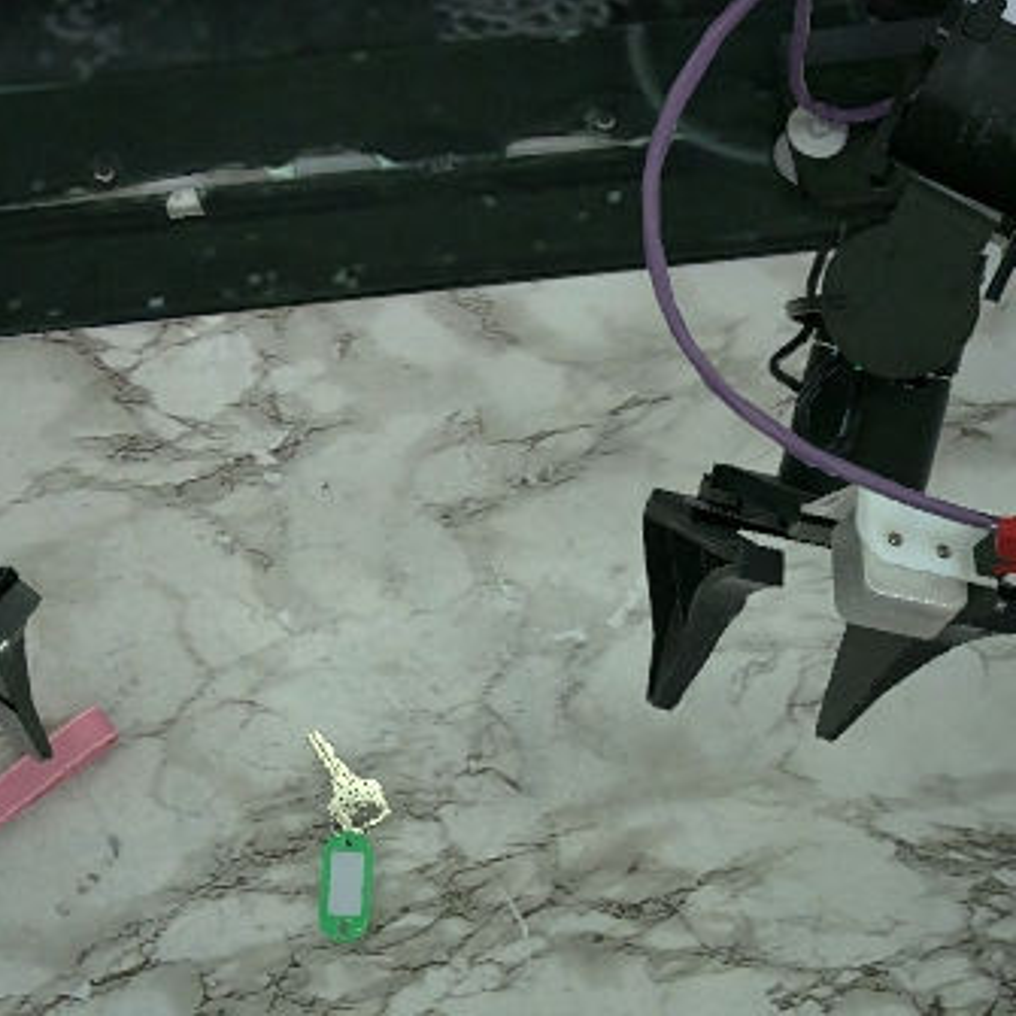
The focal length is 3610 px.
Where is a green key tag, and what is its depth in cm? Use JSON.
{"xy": [335, 908], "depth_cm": 158.4}
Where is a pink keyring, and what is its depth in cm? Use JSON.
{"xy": [89, 741], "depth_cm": 158.9}
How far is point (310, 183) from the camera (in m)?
1.717
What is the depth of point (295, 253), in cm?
170.3
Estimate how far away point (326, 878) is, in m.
1.588
